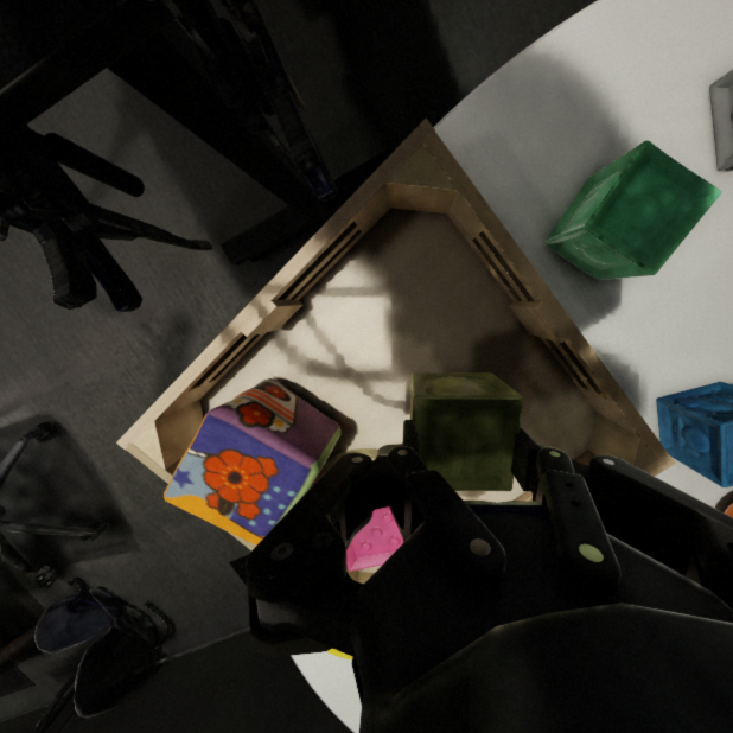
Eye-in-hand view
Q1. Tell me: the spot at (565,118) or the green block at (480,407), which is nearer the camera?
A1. The green block at (480,407)

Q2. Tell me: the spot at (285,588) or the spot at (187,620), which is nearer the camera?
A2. The spot at (285,588)

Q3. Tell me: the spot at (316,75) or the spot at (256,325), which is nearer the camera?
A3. The spot at (256,325)

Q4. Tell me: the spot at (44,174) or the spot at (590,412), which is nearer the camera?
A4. The spot at (590,412)

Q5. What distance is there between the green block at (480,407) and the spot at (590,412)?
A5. About 16.0 centimetres

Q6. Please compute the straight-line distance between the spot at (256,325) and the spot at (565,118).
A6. About 25.1 centimetres

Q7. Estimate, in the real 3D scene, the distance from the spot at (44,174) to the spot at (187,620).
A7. About 183.0 centimetres

